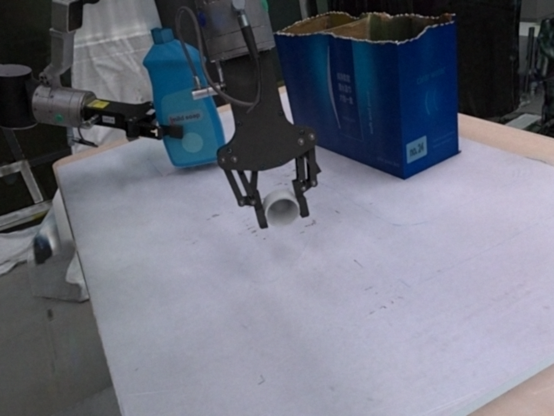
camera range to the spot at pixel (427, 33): 56.7 centimetres.
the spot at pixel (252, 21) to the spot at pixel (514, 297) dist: 30.0 centimetres.
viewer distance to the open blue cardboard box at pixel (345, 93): 65.7 centimetres.
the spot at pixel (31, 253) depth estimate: 203.9 centimetres.
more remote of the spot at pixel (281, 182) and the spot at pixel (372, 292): The spot at pixel (281, 182).
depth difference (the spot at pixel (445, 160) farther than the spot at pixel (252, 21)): 23.5 centimetres.
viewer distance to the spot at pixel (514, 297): 41.4 centimetres.
